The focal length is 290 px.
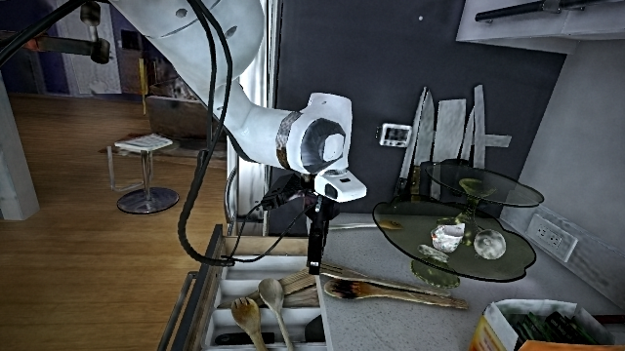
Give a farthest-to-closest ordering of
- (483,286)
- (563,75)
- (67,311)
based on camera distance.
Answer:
(67,311) → (563,75) → (483,286)

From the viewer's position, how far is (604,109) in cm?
69.1

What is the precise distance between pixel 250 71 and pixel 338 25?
0.24 meters

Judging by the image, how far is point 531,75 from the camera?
2.600ft

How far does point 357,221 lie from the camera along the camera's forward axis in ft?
2.80

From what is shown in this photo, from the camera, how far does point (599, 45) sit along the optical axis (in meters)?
0.71

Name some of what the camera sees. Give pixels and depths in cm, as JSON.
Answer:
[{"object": "large green glass cake stand", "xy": [408, 213], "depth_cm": 68.7}, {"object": "small green glass cake stand", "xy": [488, 187], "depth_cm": 57.1}, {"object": "open drawer", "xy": [197, 298], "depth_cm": 59.4}, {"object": "timer", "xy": [394, 135], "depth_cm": 78.5}, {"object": "burnt wooden spoon", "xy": [337, 287], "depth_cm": 59.3}, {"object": "cleaver", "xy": [456, 113], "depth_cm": 79.5}]

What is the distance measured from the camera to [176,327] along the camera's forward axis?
4.882 ft

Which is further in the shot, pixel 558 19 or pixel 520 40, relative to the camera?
pixel 520 40

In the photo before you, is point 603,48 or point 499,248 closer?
point 499,248

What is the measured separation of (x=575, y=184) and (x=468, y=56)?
0.42 m

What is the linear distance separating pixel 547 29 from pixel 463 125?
0.34 m

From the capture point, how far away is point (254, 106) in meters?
0.48

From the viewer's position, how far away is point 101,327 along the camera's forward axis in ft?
4.75

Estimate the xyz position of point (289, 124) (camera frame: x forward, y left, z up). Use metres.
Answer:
(0.442, 0.034, 0.077)

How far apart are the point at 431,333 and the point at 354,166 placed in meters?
0.45

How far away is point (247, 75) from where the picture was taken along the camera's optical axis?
73.6 centimetres

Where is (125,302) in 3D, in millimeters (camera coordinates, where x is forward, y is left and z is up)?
(1594, 1011, -689)
